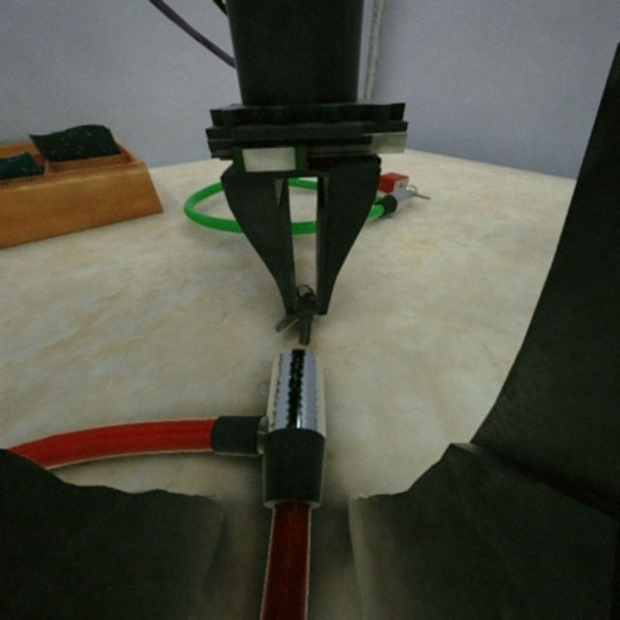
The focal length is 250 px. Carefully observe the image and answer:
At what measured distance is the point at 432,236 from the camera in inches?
10.26

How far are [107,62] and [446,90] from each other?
647 millimetres

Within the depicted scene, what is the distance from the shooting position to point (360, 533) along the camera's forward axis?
6.9 cm

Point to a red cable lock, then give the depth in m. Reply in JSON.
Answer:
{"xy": [304, 448], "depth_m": 0.088}

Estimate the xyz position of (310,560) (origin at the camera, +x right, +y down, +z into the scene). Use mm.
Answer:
(0, 85, 84)

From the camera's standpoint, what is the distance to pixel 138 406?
0.125 m

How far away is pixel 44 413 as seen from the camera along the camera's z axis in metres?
0.123

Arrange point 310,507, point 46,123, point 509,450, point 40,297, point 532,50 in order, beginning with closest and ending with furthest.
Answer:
point 509,450 → point 310,507 → point 40,297 → point 46,123 → point 532,50

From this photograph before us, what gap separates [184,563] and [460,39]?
0.818m

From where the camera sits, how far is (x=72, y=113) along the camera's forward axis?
401mm

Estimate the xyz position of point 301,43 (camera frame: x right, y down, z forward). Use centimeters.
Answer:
(-0.3, -9.9, 9.2)

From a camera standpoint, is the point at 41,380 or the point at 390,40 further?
the point at 390,40

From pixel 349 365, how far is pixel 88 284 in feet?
0.715

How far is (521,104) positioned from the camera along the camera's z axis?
0.468 m

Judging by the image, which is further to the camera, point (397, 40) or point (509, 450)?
point (397, 40)

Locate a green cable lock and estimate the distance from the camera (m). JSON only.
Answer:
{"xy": [391, 201], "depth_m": 0.284}

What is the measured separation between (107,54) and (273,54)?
520 millimetres

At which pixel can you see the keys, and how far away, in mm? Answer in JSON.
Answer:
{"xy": [308, 312], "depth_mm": 156}

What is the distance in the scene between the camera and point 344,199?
0.109 meters

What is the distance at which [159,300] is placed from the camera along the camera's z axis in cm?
18.7
